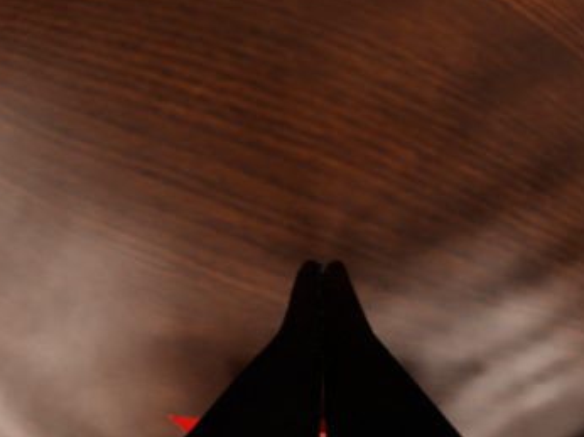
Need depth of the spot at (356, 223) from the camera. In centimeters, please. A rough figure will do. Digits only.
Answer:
10
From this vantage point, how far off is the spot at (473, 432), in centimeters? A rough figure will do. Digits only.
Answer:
13
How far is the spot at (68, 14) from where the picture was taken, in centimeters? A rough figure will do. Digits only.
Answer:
8
